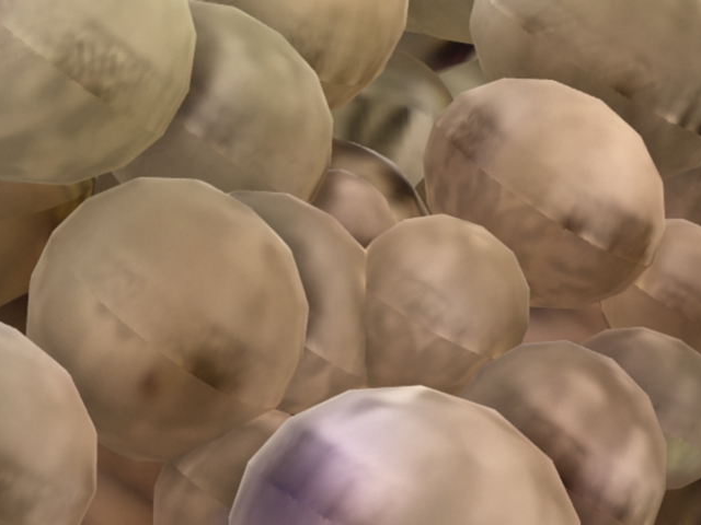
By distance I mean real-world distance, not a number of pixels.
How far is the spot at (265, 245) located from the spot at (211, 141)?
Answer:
about 44mm
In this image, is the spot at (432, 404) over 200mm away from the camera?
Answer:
yes
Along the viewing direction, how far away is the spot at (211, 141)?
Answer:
about 373mm
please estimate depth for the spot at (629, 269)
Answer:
about 401mm
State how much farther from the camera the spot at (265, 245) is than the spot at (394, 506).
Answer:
about 49mm
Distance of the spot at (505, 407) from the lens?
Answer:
about 345mm
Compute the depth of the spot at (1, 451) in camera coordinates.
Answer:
about 297mm
